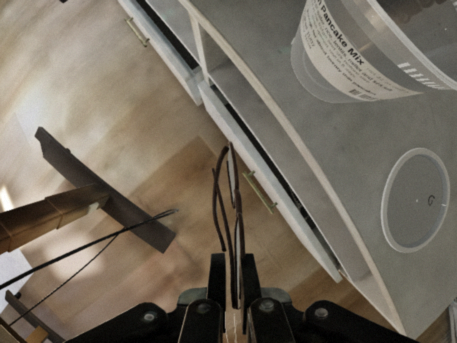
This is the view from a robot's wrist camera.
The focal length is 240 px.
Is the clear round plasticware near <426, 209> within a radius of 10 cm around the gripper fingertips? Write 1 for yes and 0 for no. 0
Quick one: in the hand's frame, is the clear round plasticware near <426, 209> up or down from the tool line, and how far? down 1.1 cm
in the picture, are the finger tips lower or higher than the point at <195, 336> higher
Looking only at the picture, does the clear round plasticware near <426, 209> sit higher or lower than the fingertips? higher
